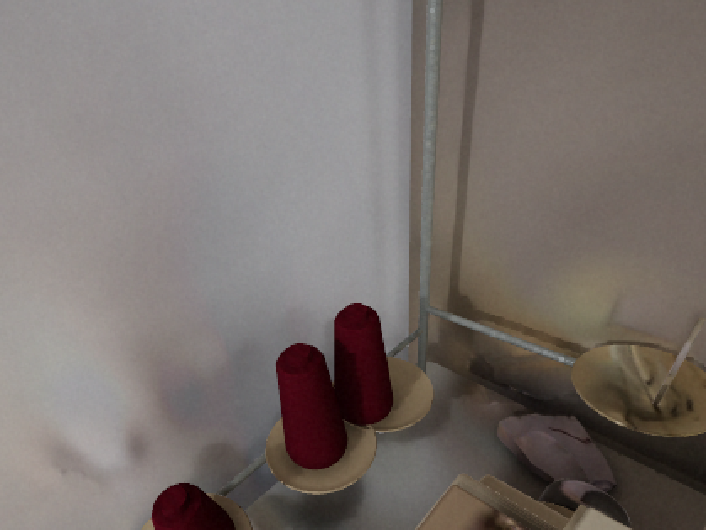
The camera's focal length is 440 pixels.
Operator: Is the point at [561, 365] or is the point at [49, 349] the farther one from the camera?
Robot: The point at [561, 365] is more distant.
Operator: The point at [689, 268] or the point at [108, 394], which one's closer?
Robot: Pretty sure it's the point at [108, 394].
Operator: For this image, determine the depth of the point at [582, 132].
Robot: 44.3 cm from the camera.
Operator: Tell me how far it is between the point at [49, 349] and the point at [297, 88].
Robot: About 30.2 cm, straight-line.
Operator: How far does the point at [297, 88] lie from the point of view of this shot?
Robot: 42.0 cm from the camera.
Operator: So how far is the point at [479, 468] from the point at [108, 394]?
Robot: Estimated: 39.1 cm.
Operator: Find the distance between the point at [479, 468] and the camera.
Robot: Roughly 46.9 cm.
